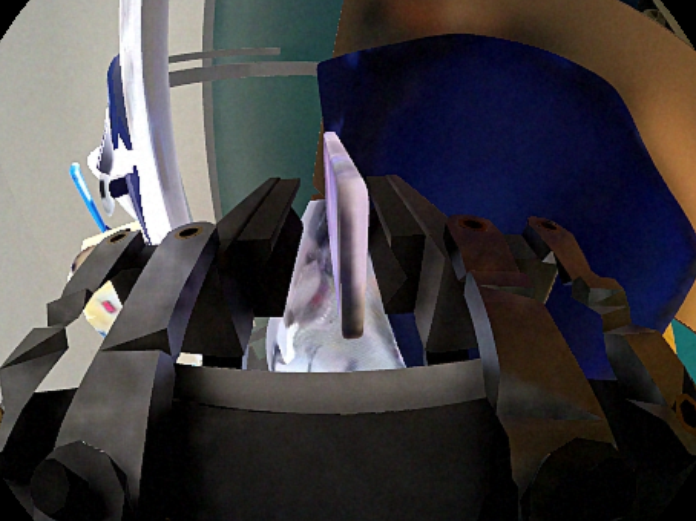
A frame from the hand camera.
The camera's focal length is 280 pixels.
1. If you measured from the camera, would the phone at x=351, y=253 or the blue rod at x=82, y=187 be closer?
phone
2. Determine whether the point at x=442, y=267 or the point at x=578, y=446 is closer to the camera.
point at x=578, y=446
3. What's the depth to the point at x=370, y=112? Give it in centimetres. Round it. Digits only.
21
4. What's the depth to the point at x=661, y=258? Give it in centimetres. Round it. Digits only.
6
